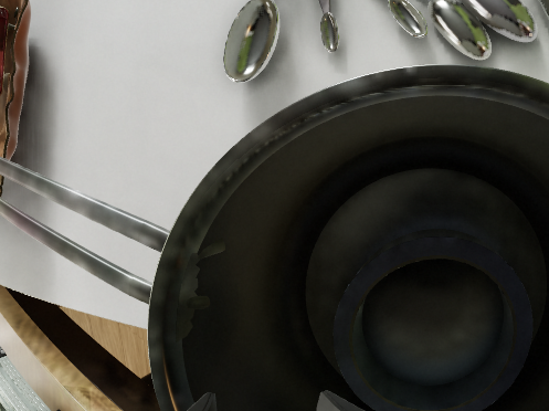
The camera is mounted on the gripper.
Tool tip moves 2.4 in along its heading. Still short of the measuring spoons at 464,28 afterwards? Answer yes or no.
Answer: yes
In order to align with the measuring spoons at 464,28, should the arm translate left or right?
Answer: right
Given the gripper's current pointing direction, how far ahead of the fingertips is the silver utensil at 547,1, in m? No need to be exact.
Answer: 0.08 m
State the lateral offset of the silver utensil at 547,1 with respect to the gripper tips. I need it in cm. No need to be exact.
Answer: right by 14 cm
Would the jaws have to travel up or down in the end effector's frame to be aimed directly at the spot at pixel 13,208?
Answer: up
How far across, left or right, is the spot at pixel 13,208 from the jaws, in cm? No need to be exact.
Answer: left by 11 cm
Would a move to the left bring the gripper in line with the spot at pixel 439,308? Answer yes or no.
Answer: no
